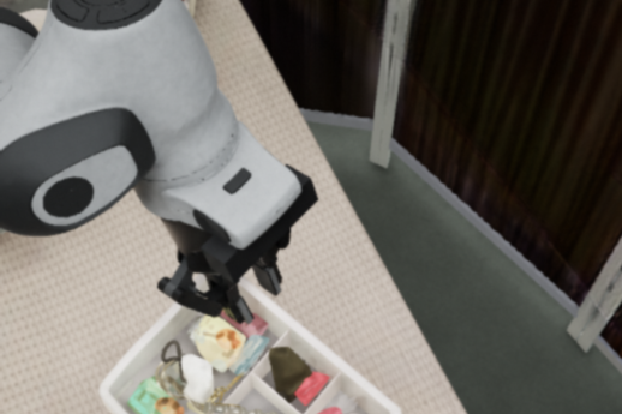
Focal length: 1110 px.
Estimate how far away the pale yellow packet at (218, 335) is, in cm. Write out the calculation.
Real size ~ 3.4 cm
Edges: (201, 353), (230, 325)
Size in the image = sqrt((230 - 201)**2 + (353 - 325)**2) = 40 px
Distance = focal length * real size / size in the image = 1110 * 3.4 / 40 = 94.3 cm
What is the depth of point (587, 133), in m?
1.482
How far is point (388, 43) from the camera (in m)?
1.745
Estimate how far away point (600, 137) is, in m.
1.458
